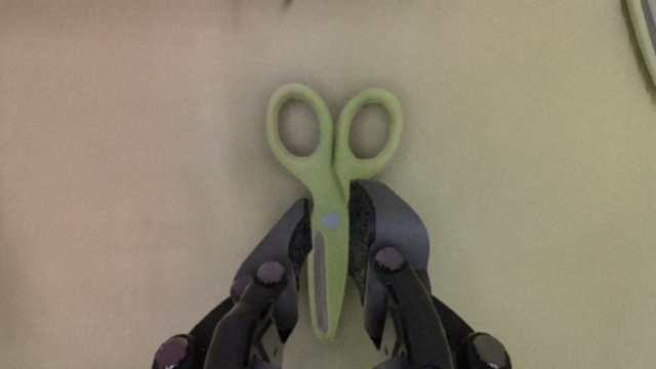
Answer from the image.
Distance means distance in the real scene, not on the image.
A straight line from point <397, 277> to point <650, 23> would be 0.170m long.
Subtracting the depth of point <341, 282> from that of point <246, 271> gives -0.042m.
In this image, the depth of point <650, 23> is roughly 0.121m.
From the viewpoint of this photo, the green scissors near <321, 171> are 0.122m away.
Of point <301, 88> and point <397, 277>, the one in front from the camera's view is point <397, 277>.
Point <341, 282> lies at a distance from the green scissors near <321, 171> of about 0.058m.
